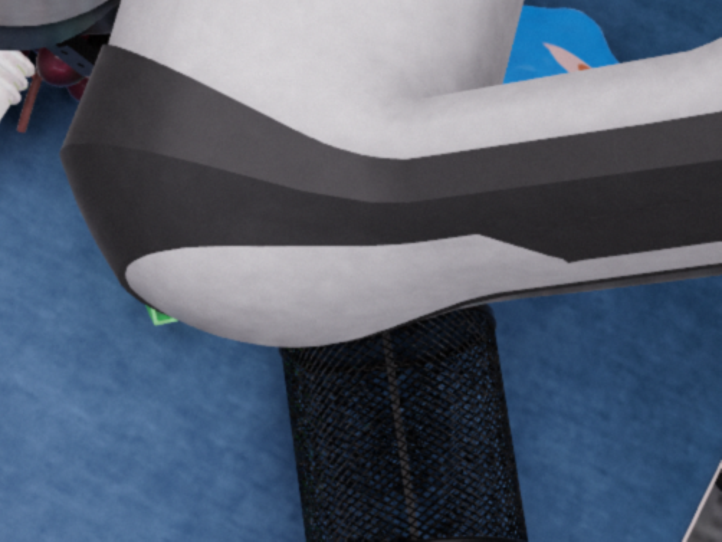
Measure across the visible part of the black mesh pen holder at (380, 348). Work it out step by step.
True span ≈ 7.9 cm
Edges: (295, 453), (509, 422)
Apparent span = √((509 − 295)² + (453 − 422)²) = 216 px
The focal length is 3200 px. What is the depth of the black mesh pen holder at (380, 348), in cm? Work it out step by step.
Depth = focal length × true span / apparent span = 3200 × 7.9 / 216 = 117.0 cm
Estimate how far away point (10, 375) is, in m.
1.249
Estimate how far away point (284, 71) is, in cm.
73.7
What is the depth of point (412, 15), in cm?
74.8
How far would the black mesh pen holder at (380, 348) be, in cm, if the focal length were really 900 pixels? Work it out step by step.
Depth = focal length × true span / apparent span = 900 × 7.9 / 216 = 32.9 cm
